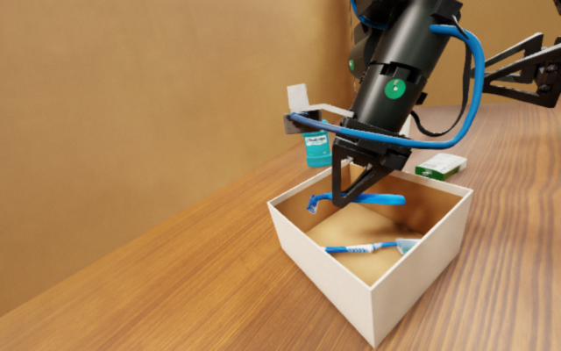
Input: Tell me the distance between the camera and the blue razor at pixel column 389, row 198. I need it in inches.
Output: Roughly 9 inches
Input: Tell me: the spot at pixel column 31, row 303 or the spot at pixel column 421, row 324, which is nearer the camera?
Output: The spot at pixel column 421, row 324
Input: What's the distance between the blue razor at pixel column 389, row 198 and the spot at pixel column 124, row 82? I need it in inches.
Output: Roughly 21 inches
